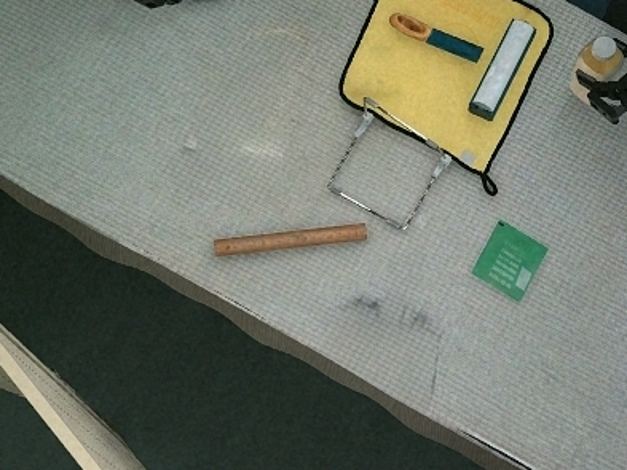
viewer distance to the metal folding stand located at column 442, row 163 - 3.20m
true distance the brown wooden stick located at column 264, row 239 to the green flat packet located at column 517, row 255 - 0.39m
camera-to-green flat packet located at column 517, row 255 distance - 3.17m
